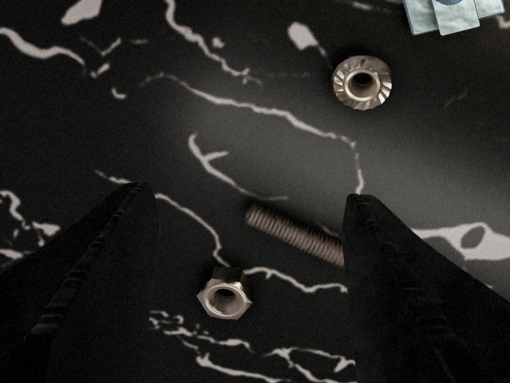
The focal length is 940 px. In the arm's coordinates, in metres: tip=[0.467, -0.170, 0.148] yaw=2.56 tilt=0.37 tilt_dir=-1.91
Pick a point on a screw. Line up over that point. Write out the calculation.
Screw: pixel (282, 229)
Spot straight below the gripper: (283, 4)
Error right in the image ≈ 0.001 m
Error up in the image ≈ -0.056 m
Image right, in the arm's axes = (cos(yaw), sin(yaw)) = (cos(2.56), sin(2.56)) = (-0.836, 0.549)
Image up, in the arm's axes = (-sin(yaw), cos(yaw)) = (-0.549, -0.836)
Move = error right * image right + error up * image up = 0.001 * (-0.836, 0.549) + (-0.056) * (-0.549, -0.836) = (0.030, 0.047) m
New position = tip + move = (0.467, -0.170) + (0.030, 0.047) = (0.497, -0.123) m
Distance to move = sqrt(0.030^2 + 0.047^2) = 0.056 m
Lined up before the move (within 0.02 m)? 0.056 >= 0.02, so no
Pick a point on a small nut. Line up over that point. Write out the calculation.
Small nut: pixel (234, 307)
Spot straight below the gripper: (283, 4)
Error right in the image ≈ -0.012 m
Error up in the image ≈ -0.081 m
Image right, in the arm's axes = (cos(yaw), sin(yaw)) = (cos(2.56), sin(2.56)) = (-0.836, 0.549)
Image up, in the arm's axes = (-sin(yaw), cos(yaw)) = (-0.549, -0.836)
Move = error right * image right + error up * image up = -0.012 * (-0.836, 0.549) + (-0.081) * (-0.549, -0.836) = (0.055, 0.061) m
New position = tip + move = (0.467, -0.170) + (0.055, 0.061) = (0.522, -0.109) m
Distance to move = sqrt(0.055^2 + 0.061^2) = 0.082 m
Lined up before the move (within 0.02 m)? 0.082 >= 0.02, so no
